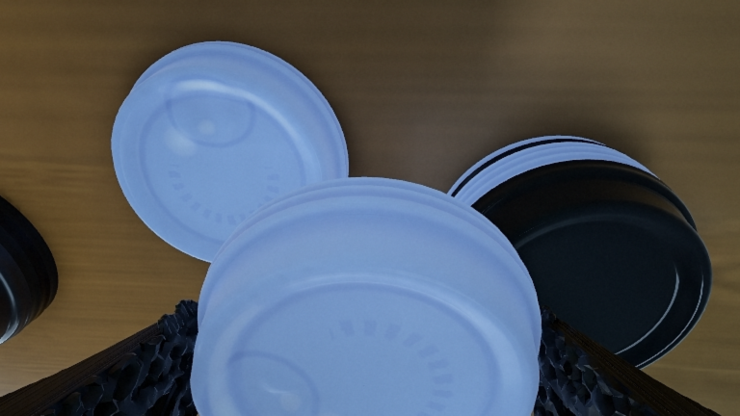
The distance from the camera to the spot at <396, 362> is eight centimetres.
For the white lid @ <566, 155> versus the black lid @ <21, 222>, the deeper object is the black lid.
From where the picture was taken, the spot at <423, 346> is about eight centimetres away.
Out of the spot at <269, 383> and the spot at <246, 95>, the one further from the camera is the spot at <246, 95>.
Judging by eye, the spot at <602, 197> is ten centimetres from the camera.
The straight-line distance between the spot at <435, 196> and the white lid @ <566, 155> is six centimetres.
The spot at <543, 326> has a depth from the camera of eight centimetres.
